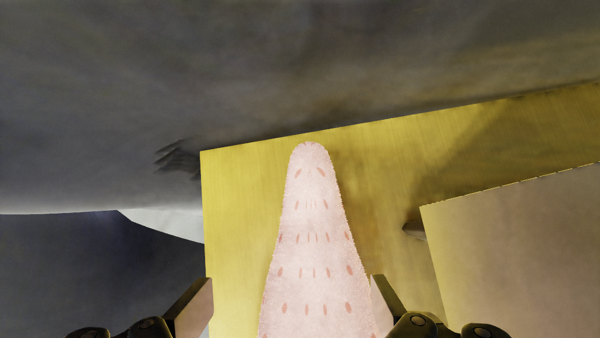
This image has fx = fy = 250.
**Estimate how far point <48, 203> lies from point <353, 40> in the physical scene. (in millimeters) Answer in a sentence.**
It comes to 414 mm.

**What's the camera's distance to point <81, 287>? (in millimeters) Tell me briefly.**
Around 480 mm.

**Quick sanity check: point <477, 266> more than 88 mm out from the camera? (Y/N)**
Y

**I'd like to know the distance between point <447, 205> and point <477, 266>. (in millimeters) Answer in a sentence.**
It comes to 47 mm.

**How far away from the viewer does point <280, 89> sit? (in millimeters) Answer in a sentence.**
Point <280, 89> sits about 304 mm away.

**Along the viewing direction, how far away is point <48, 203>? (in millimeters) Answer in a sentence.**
It's about 327 mm away.

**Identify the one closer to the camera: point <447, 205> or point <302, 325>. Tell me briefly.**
Should be point <447, 205>.

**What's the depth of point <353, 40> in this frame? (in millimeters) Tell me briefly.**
Roughly 203 mm from the viewpoint.

